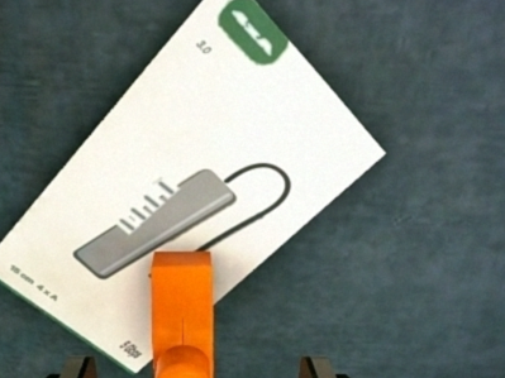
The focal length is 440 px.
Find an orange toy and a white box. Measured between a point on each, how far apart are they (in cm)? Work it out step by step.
Orange toy: pixel (179, 363), depth ≈ 20.9 cm
White box: pixel (208, 159), depth ≈ 21.8 cm
Difference in the image plane ≈ 10.0 cm
Depth difference = 21.8 − 20.9 = 0.9 cm
Distance = √(difference in the image plane² + depth difference²) = √(10.0² + 0.9²) = 10.0 cm
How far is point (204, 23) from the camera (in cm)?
19.2
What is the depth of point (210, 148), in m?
0.216
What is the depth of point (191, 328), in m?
0.222
